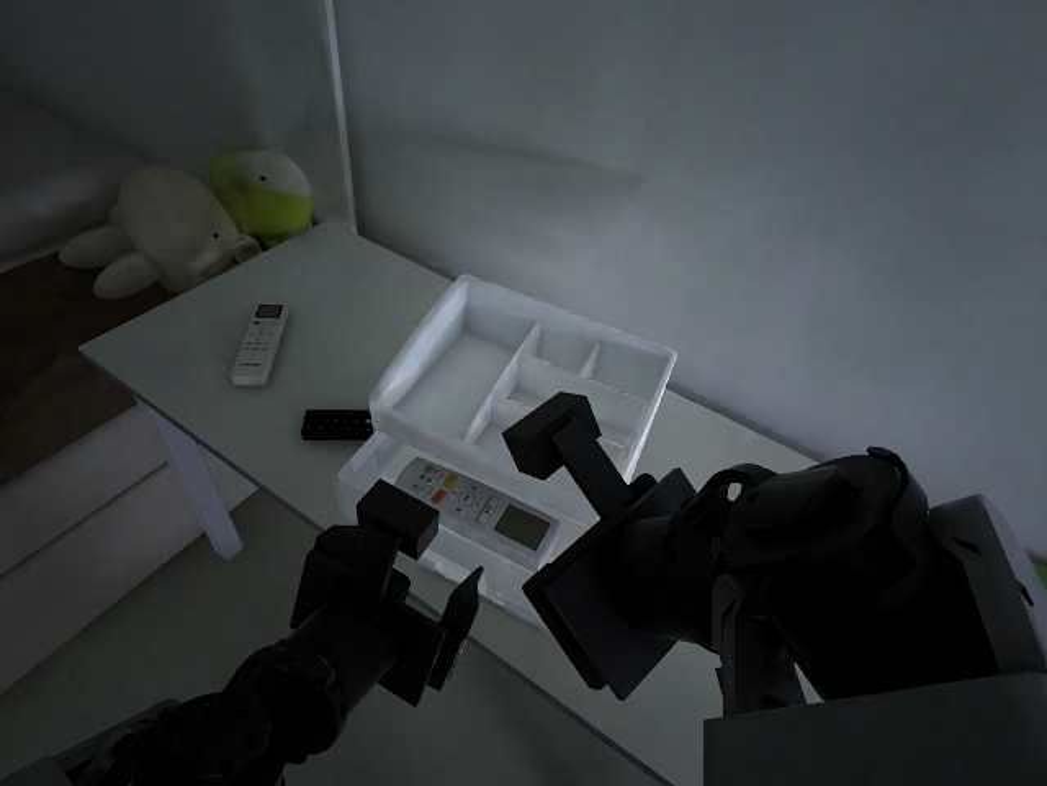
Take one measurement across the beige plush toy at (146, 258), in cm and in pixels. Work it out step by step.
Real span ~ 25.2 cm
Edges: (108, 299), (210, 191)
Apparent span = sqrt((210 - 108)**2 + (299 - 191)**2) = 149 px
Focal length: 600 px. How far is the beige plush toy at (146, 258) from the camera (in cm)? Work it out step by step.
Distance = focal length * real span / apparent span = 600 * 25.2 / 149 = 101.5 cm
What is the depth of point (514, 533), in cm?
50.4
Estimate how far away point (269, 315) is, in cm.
88.4
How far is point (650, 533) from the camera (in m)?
0.28
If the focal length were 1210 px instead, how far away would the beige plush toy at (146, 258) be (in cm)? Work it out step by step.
Distance = focal length * real span / apparent span = 1210 * 25.2 / 149 = 204.6 cm
